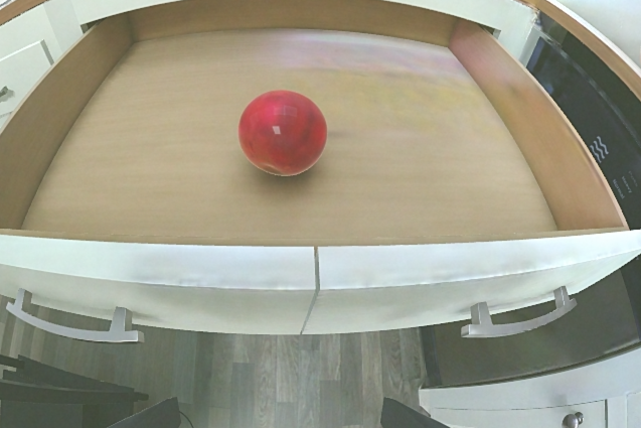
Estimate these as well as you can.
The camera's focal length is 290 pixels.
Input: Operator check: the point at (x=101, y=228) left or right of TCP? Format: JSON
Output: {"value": "left"}
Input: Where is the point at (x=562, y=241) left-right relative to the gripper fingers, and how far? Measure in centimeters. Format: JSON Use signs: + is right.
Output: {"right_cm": 17.4}
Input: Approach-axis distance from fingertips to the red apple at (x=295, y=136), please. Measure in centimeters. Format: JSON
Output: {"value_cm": 10.7}
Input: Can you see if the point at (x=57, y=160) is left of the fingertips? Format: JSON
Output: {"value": true}
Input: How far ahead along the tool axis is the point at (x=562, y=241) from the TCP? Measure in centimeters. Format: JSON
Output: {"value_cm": 1.9}
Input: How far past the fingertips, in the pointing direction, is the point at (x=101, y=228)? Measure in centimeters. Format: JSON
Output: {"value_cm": 14.2}
